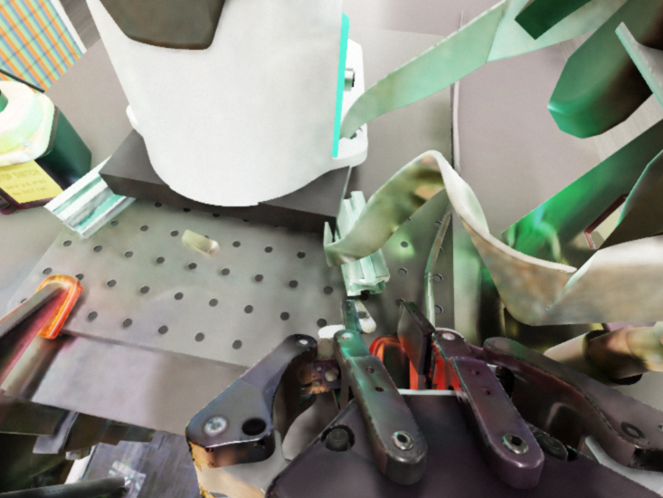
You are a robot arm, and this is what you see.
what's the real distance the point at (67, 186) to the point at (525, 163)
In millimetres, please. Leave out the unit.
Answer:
427
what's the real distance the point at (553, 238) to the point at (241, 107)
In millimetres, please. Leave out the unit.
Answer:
188
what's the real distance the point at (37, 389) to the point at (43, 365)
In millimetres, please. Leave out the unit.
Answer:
16
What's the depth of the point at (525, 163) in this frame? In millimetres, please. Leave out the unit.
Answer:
327
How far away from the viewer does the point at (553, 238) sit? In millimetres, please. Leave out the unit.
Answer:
186
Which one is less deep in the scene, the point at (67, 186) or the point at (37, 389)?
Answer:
point at (37, 389)
